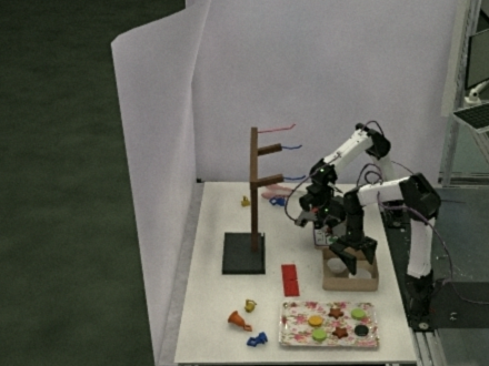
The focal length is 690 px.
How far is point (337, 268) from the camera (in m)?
2.377
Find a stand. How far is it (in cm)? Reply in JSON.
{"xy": [251, 254], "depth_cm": 238.7}
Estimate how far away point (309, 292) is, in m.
2.264
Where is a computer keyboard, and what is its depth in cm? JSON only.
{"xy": [485, 115], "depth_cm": 257.5}
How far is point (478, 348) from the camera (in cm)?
208.1
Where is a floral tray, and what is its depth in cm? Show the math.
Pixel: (300, 332)
Edge pixels: (279, 323), (377, 324)
Size in the image = sqrt((377 - 279)^2 + (324 - 323)^2) = 98 px
Real size: about 30.4 cm
Distance from the camera = focal length * real size / size in the image = 690 * 30.4 / 98 = 214.0 cm
